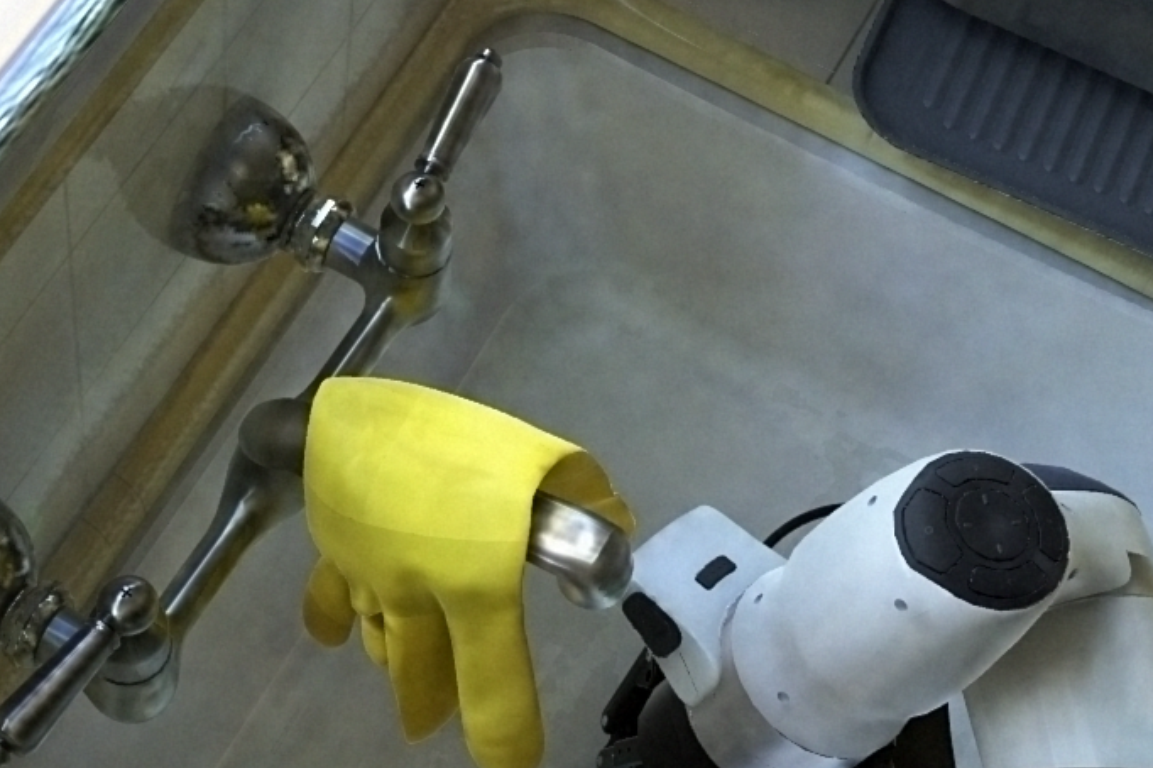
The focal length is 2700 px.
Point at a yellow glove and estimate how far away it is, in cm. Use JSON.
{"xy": [440, 532], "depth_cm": 97.1}
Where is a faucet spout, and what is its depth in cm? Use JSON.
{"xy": [597, 548], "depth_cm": 96.6}
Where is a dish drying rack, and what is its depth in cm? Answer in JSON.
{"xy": [1082, 24], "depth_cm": 127.6}
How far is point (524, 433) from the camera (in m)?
0.991
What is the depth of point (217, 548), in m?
1.026
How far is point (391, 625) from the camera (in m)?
1.006
